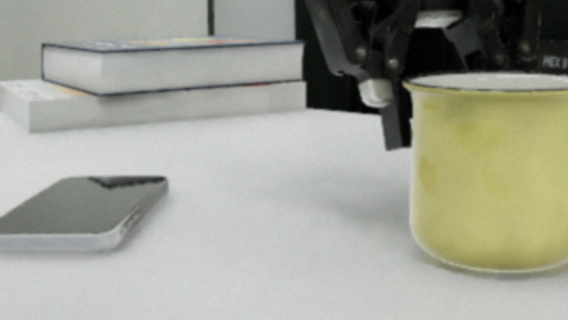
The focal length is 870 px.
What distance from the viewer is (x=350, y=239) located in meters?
0.465

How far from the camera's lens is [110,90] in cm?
85.9

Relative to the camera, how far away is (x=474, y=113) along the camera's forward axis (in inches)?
15.12

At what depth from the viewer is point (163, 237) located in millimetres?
477

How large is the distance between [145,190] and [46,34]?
1645mm

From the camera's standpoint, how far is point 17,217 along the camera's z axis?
48.3cm

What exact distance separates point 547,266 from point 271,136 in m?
0.426

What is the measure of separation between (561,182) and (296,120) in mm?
516

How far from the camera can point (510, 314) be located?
13.92 inches

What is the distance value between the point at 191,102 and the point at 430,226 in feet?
1.724

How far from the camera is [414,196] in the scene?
42.3 centimetres

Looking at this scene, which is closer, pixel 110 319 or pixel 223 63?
pixel 110 319

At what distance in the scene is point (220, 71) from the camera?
918mm

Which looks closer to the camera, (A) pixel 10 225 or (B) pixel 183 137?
(A) pixel 10 225

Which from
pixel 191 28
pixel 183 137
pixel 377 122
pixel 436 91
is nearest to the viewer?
pixel 436 91

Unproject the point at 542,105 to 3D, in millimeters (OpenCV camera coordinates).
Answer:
(113, -24, 378)

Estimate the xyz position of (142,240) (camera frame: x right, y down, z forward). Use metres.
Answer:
(-0.076, 0.043, 0.472)
